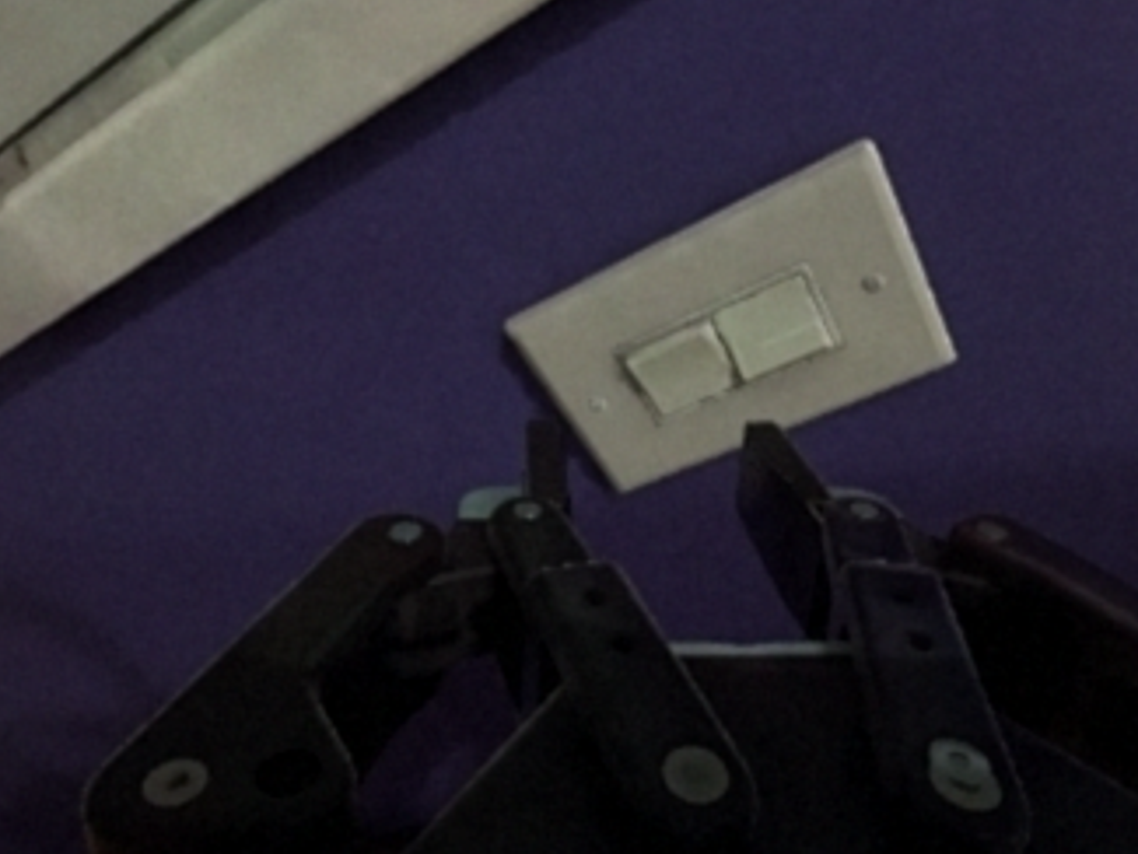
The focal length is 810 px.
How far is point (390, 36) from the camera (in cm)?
21.1
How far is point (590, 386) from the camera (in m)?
0.28
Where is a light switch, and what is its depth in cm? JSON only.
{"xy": [859, 274], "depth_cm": 24.7}
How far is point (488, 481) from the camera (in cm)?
31.5
